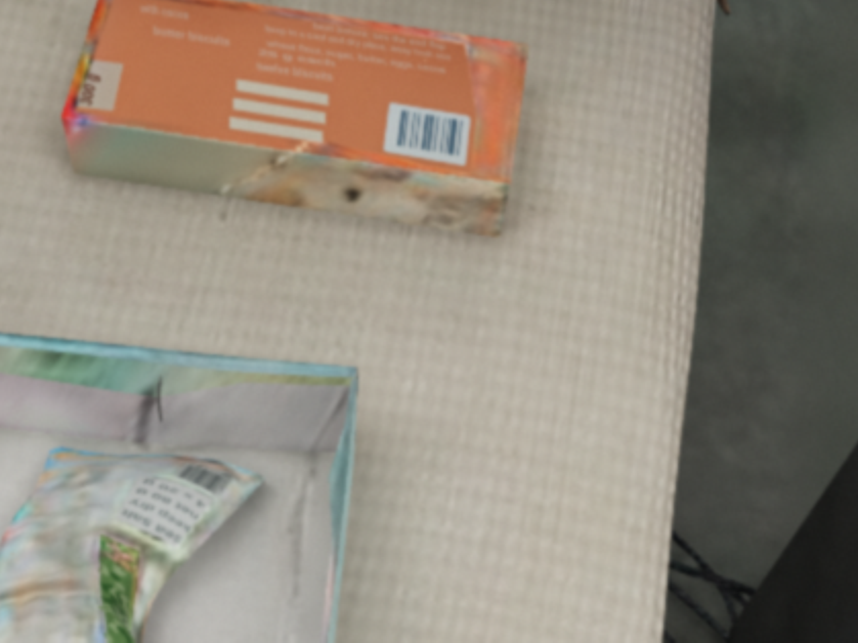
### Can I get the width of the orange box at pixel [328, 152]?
Around 99 mm.

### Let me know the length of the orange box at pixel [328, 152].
Around 220 mm.

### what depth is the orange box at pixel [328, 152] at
Around 875 mm.

